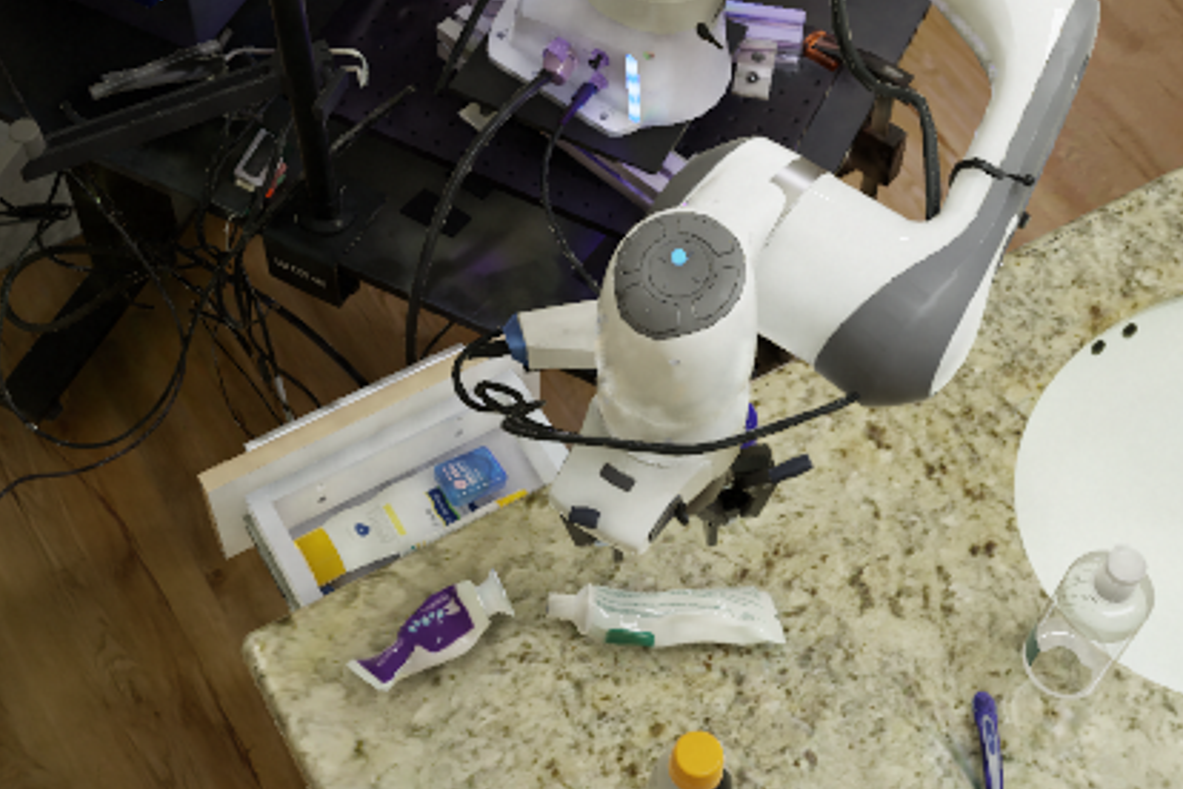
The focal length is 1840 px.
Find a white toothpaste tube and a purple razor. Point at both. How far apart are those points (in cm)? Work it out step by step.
White toothpaste tube: pixel (615, 627), depth: about 128.8 cm
Purple razor: pixel (987, 707), depth: about 127.4 cm
Gap in the image plane: about 26.2 cm
Depth gap = 128.8 - 127.4 = 1.4 cm
Distance = sqrt(gap in the image plane^2 + depth gap^2) = sqrt(26.2^2 + 1.4^2) = 26.2 cm
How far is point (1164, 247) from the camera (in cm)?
148.5
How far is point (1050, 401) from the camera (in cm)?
148.3
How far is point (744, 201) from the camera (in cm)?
97.8
